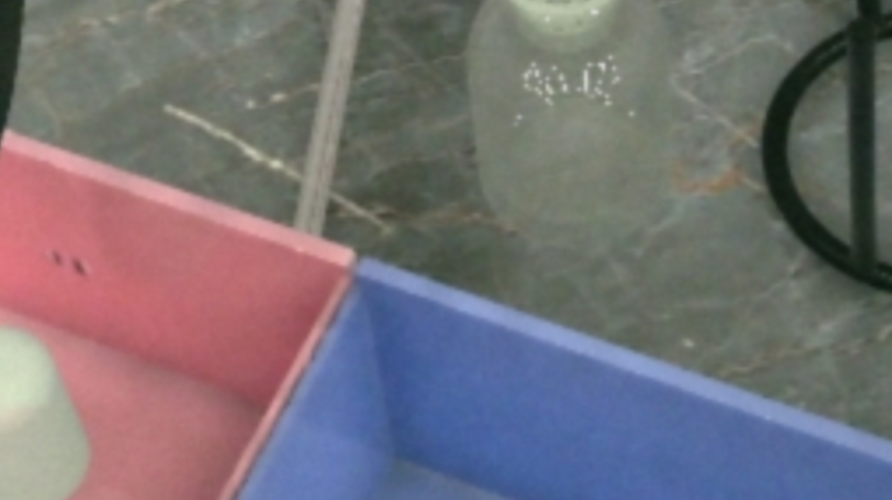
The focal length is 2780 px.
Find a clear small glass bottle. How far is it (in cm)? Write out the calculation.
Position in the image: (599, 75)
Edges: (472, 116), (671, 102)
Size in pixels = sqrt((671 - 472)^2 + (116 - 102)^2) = 199 px
Actual size: about 4.5 cm
Distance from the camera = focal length * actual size / size in pixels = 2780 * 4.5 / 199 = 62.9 cm
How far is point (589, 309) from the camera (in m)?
0.641
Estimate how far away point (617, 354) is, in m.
0.544
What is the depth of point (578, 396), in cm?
56.0
